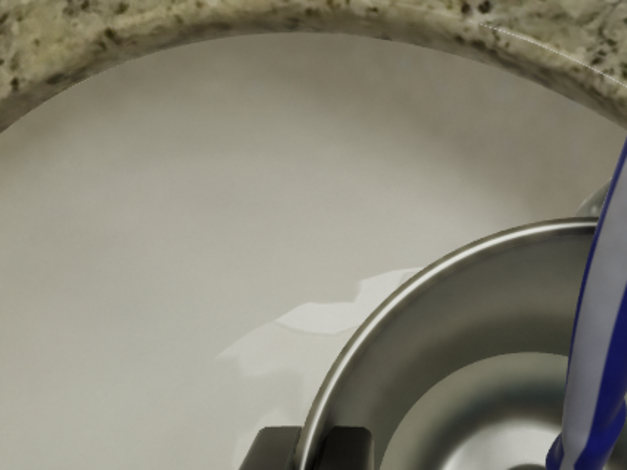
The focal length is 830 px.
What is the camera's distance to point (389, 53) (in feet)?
1.171

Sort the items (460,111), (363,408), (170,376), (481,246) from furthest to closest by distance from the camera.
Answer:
1. (170,376)
2. (460,111)
3. (363,408)
4. (481,246)

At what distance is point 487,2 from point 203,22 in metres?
0.108

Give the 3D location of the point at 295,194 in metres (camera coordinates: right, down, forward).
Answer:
(-0.009, -0.020, 0.422)

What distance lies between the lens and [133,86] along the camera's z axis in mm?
371

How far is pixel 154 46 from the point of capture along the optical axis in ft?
1.095

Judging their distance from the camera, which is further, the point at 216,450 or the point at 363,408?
the point at 216,450

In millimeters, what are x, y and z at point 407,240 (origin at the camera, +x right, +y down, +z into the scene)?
(49, 3, 430)

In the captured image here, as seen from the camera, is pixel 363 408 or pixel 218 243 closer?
pixel 363 408

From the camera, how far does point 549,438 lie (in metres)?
0.191

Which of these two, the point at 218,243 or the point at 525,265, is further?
the point at 218,243

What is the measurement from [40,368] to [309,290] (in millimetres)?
132

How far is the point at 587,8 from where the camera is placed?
0.976 feet

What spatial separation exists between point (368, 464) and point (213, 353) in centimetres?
31.4

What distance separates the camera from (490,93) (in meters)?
0.358

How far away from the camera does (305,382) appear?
0.416m

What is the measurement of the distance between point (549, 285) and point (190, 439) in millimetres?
291

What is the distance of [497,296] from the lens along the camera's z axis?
0.146m

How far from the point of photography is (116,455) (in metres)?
0.391

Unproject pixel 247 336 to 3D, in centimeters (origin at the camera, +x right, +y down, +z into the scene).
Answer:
(-3.3, 5.1, 41.9)

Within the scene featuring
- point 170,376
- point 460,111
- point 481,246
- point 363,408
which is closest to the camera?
point 481,246

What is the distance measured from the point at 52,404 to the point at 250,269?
4.39 inches

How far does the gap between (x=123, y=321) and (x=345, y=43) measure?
169 mm
